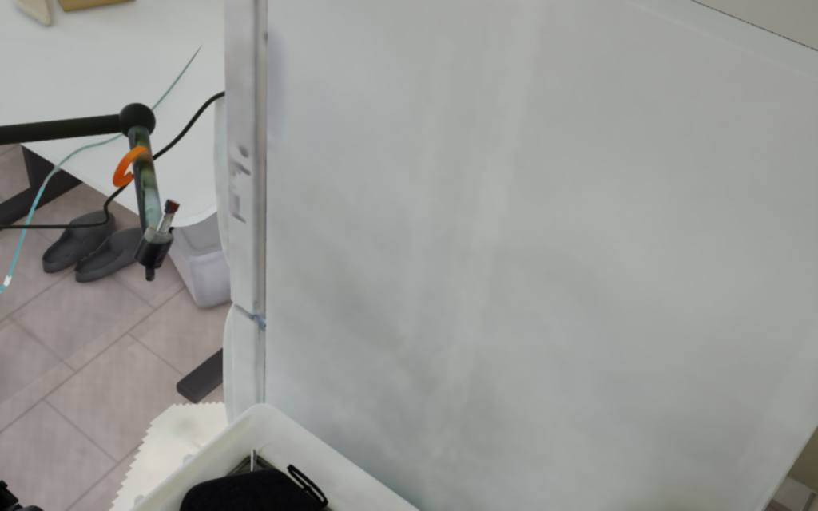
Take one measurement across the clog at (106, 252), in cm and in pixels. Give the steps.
Physical size ≈ 10.0 cm
Opposite edges: (102, 242), (116, 271)
Size in pixels = √((116 − 102)² + (271 − 242)²) = 32 px
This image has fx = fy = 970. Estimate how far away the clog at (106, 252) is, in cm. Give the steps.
Distance from the camera = focal length × physical size / size in pixels = 970 × 10.0 / 32 = 303.1 cm
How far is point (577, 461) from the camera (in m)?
1.102
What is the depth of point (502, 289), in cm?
103.3
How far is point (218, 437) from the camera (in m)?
1.353
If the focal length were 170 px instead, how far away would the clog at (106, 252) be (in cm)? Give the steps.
Distance from the camera = focal length × physical size / size in pixels = 170 × 10.0 / 32 = 53.1 cm
